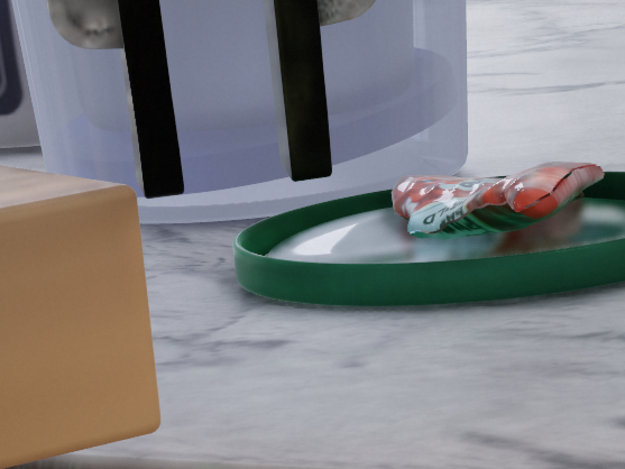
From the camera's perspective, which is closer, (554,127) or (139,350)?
(139,350)

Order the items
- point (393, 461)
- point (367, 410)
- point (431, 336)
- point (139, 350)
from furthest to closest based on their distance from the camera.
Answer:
point (431, 336), point (367, 410), point (393, 461), point (139, 350)

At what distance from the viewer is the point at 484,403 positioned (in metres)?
0.46

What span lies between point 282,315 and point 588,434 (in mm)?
114

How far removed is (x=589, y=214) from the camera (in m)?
0.58

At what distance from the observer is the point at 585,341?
1.631 ft

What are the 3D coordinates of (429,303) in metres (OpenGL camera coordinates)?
(0.019, -0.011, -0.534)

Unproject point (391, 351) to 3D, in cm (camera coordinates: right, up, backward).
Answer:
(1.2, -1.8, -50.5)

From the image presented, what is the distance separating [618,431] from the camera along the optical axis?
1.435ft

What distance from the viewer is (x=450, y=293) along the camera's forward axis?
1.749 feet

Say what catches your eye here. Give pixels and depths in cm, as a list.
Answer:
- green lid (375, 268): 53.6 cm
- red packet (423, 202): 57.5 cm

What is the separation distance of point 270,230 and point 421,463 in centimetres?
16.8

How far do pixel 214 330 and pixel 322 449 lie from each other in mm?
94

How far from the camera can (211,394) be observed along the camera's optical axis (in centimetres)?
48.7

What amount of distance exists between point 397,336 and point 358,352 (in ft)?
0.04

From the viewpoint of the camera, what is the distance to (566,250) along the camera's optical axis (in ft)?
1.75

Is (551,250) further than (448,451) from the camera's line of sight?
Yes

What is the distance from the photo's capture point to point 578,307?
0.52m
